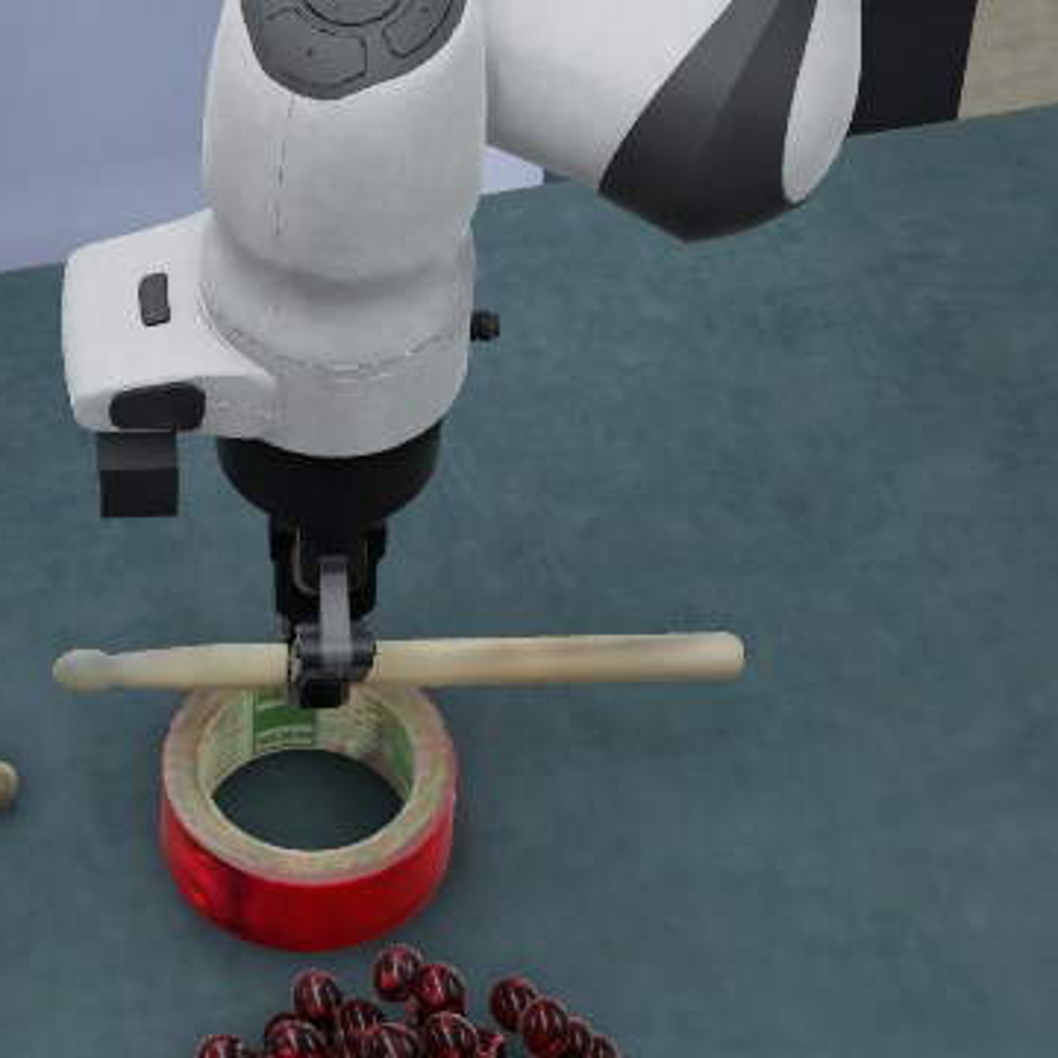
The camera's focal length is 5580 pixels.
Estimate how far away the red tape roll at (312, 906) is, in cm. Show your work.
True size ≈ 10.1 cm
Edges: (162, 819), (451, 819)
Size in pixels = 451 - 162 = 289 px
Distance = focal length × true size / size in pixels = 5580 × 10.1 / 289 = 195.0 cm
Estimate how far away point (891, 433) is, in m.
2.115
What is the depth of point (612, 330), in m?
2.145
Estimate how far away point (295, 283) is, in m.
1.730
